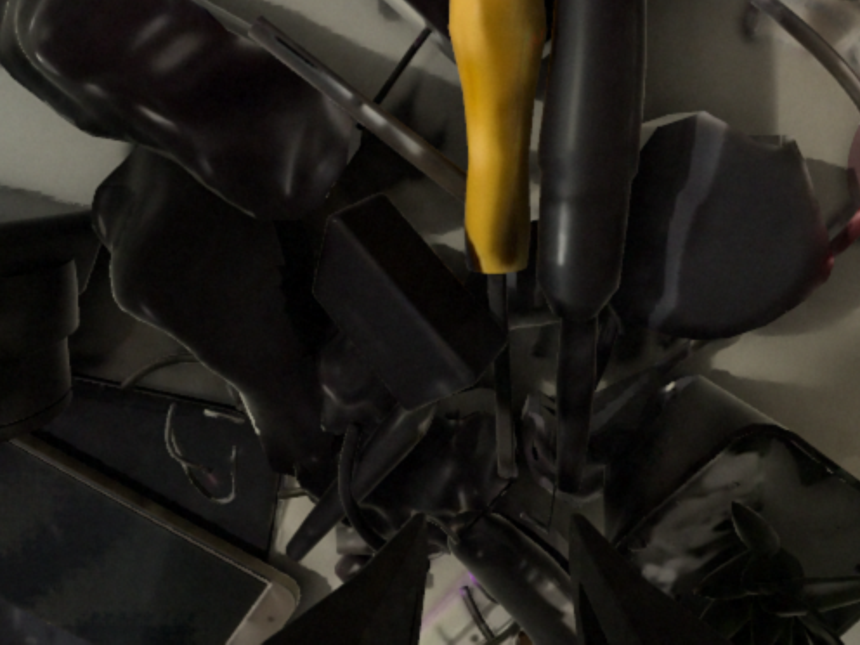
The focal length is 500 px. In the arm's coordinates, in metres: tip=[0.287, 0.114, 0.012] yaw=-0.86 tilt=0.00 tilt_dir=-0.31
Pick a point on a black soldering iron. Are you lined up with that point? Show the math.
Black soldering iron: pixel (604, 78)
Where the gripper would land: (498, 450)
Error right in the picture ≈ 0.026 m
Error up in the picture ≈ 0.110 m
Picture right, in the arm's axes = (cos(yaw), sin(yaw)) = (cos(-0.86), sin(-0.86)) = (0.652, -0.758)
Picture up, in the arm's axes = (-sin(yaw), cos(yaw)) = (0.758, 0.652)
Move = error right × picture right + error up × picture up = 0.026 × (0.652, -0.758) + 0.110 × (0.758, 0.652) = (0.100, 0.052) m
Goal = tip + move = (0.287, 0.114) + (0.100, 0.052) = (0.387, 0.166) m
Distance to move = √(0.100² + 0.052²) = 0.113 m
Lined up (within 0.02 m)? 0.113 ≥ 0.02, so no
